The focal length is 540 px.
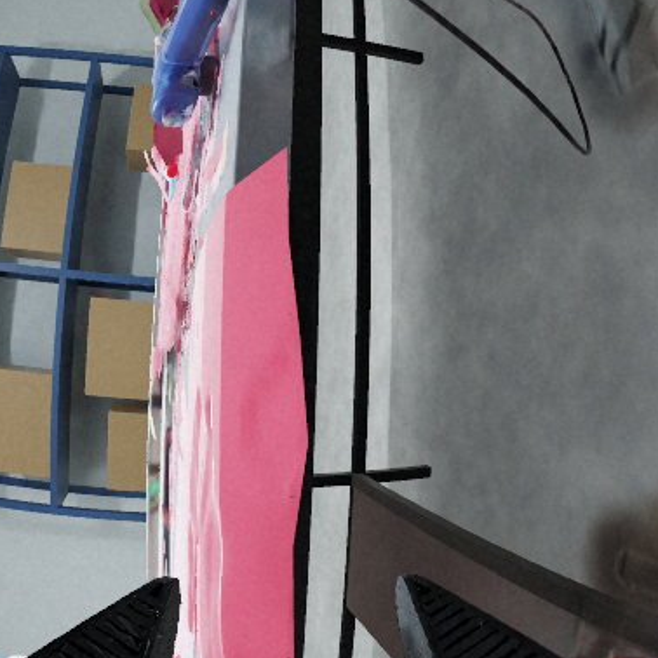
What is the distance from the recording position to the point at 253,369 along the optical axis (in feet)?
0.567

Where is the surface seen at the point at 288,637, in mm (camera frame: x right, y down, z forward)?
(-10, 96, 150)

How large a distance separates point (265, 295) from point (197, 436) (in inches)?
4.51

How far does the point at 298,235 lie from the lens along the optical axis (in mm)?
252

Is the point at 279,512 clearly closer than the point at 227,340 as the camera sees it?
Yes

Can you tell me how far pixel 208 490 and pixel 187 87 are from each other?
22.2 centimetres

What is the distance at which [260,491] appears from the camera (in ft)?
0.539

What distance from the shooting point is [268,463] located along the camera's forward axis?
0.541 feet

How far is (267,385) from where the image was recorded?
169 millimetres

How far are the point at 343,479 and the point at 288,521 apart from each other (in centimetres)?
126.2

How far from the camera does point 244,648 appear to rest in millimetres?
165

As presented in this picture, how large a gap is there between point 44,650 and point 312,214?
213mm

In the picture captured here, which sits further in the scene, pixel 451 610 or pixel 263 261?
pixel 263 261

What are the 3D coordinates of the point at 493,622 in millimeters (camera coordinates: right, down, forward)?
(34, 62, 99)

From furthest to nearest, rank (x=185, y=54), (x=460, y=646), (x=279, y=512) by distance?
1. (x=185, y=54)
2. (x=279, y=512)
3. (x=460, y=646)

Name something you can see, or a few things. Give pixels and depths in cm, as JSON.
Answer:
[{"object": "blue glue gun", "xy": [178, 94], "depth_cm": 28.7}, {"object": "red paper sheet", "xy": [255, 449], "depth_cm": 17.1}]

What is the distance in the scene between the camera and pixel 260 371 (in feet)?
0.558

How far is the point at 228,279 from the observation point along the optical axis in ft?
0.625
